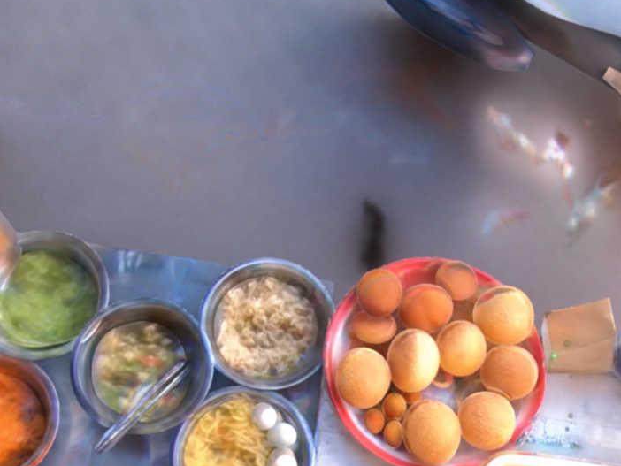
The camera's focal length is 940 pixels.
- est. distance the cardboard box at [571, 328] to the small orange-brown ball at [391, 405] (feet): 1.1
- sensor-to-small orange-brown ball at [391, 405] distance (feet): 5.0
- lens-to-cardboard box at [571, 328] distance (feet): 5.2
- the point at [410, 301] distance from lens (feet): 5.1
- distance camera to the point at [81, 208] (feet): 8.2
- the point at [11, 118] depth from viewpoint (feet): 8.5
